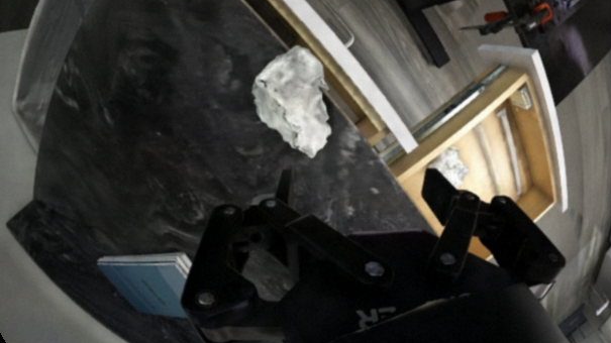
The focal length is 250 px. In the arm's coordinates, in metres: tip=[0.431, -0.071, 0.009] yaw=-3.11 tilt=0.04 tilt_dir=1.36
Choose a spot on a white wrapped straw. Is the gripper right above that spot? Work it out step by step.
White wrapped straw: pixel (495, 179)
Where the gripper would land: (344, 130)
Gap right in the image ≈ 0.350 m
Gap up in the image ≈ -0.145 m
Image right, in the arm's axes = (cos(yaw), sin(yaw)) = (cos(-3.11), sin(-3.11)) = (-1.000, -0.032)
Image up, in the arm's axes = (-sin(yaw), cos(yaw)) = (0.032, -1.000)
Move = gap right × image right + gap up × image up = 0.350 × (-1.000, -0.032) + (-0.145) × (0.032, -1.000) = (-0.355, 0.134) m
New position = tip + move = (0.431, -0.071) + (-0.355, 0.134) = (0.076, 0.063) m
Distance to move = √((-0.355)² + 0.134²) = 0.379 m
Lined up (within 0.02 m)? 0.379 ≥ 0.02, so no
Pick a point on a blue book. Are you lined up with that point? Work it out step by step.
Blue book: pixel (142, 288)
Where the gripper would land: (344, 130)
Gap right in the image ≈ -0.343 m
Gap up in the image ≈ -0.279 m
Image right, in the arm's axes = (cos(yaw), sin(yaw)) = (cos(-3.11), sin(-3.11)) = (-1.000, -0.032)
Image up, in the arm's axes = (-sin(yaw), cos(yaw)) = (0.032, -1.000)
Move = gap right × image right + gap up × image up = -0.343 × (-1.000, -0.032) + (-0.279) × (0.032, -1.000) = (0.334, 0.290) m
New position = tip + move = (0.431, -0.071) + (0.334, 0.290) = (0.765, 0.219) m
Distance to move = √(0.334² + 0.290²) = 0.442 m
Lined up (within 0.02 m)? 0.442 ≥ 0.02, so no
